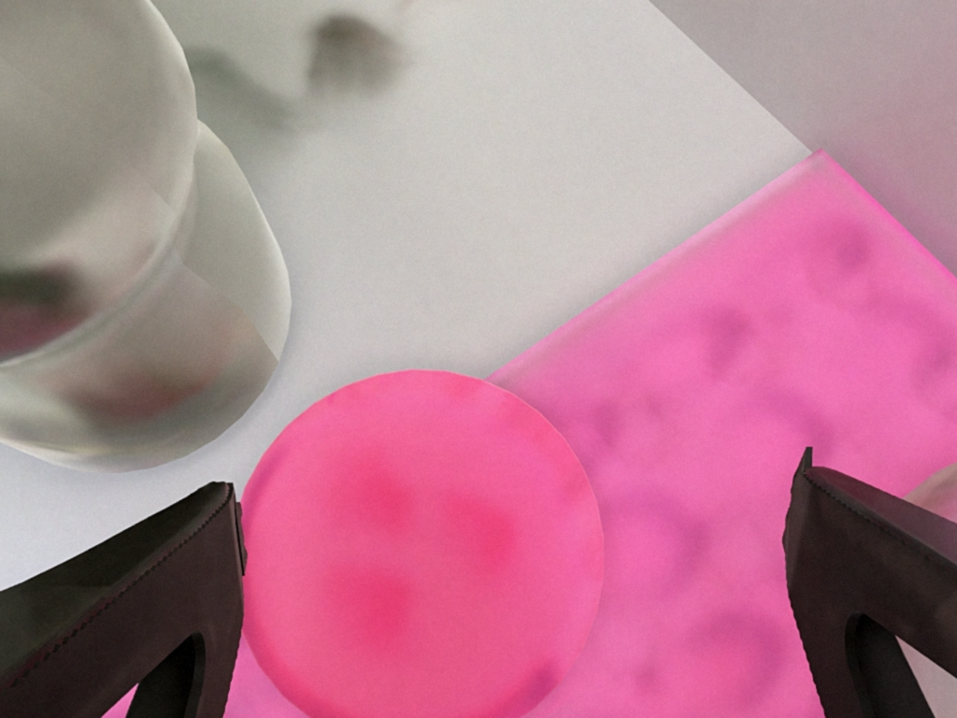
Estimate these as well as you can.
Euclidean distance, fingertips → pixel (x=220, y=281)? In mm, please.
About 52mm straight-line.
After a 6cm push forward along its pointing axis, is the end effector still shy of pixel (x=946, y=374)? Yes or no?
no
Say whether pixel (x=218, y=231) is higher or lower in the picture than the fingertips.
Pixel (x=218, y=231) is higher in the picture.
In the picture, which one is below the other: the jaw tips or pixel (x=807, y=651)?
In the picture, pixel (x=807, y=651) is below the jaw tips.
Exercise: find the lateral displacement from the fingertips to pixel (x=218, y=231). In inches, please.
Close to 1.6in to the left.
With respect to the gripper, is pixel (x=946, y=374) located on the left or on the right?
Right, I think.
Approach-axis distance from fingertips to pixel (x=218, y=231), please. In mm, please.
Still 28mm.
